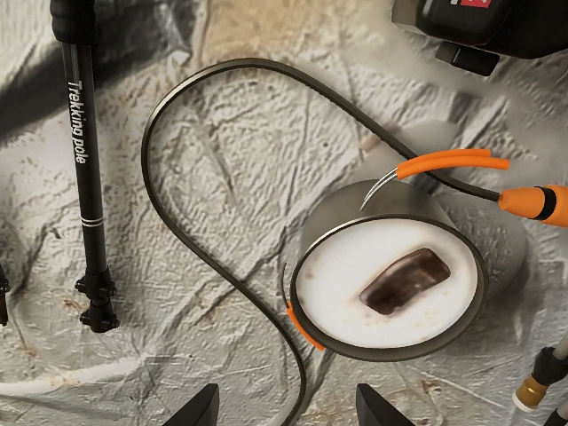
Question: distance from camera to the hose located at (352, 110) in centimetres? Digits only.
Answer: 23.8

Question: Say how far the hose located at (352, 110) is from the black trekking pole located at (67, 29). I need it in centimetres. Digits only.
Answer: 17.8

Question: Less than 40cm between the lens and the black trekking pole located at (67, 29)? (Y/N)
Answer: Y

